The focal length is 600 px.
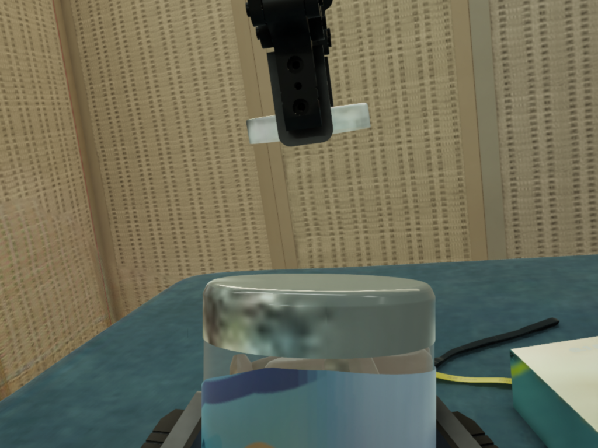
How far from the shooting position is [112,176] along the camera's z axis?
144.1 centimetres

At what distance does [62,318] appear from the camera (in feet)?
3.997

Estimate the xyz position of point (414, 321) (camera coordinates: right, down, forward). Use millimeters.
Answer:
(24, 20, 122)

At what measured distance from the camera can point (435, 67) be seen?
109.8cm

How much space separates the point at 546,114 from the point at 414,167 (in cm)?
25.0

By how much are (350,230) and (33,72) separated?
744 millimetres

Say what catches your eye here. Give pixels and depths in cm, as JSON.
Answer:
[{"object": "yellow tape measure", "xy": [459, 378], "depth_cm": 49.5}]

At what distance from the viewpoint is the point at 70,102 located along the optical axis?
4.647 feet

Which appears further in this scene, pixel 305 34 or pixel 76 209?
pixel 76 209

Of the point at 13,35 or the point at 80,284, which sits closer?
the point at 13,35

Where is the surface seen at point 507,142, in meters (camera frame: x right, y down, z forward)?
(0.378, -0.149, 1.083)

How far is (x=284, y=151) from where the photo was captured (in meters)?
1.256

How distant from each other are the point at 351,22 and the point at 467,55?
22.8cm

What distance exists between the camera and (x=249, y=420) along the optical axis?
11.8 cm

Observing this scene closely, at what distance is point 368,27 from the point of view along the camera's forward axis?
1129 millimetres

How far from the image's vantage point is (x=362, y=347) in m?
0.116

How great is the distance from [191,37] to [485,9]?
0.606 m

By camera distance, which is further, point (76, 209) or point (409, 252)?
point (76, 209)
